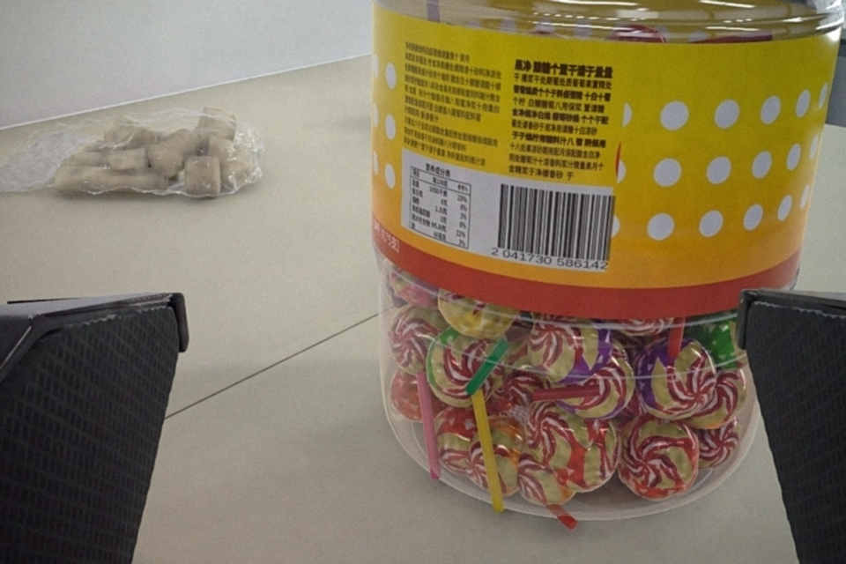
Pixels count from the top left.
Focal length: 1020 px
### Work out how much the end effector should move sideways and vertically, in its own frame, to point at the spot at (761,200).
87 millimetres to the right / 57 millimetres down.

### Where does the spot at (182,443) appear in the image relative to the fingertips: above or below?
Below.

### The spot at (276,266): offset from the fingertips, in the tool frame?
91 millimetres to the left / 170 millimetres down / 389 millimetres forward.

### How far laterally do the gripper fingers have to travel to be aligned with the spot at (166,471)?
100 millimetres to the left.

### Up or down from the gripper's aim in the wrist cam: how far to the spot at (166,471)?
164 millimetres down.

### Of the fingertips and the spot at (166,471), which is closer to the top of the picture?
The fingertips.

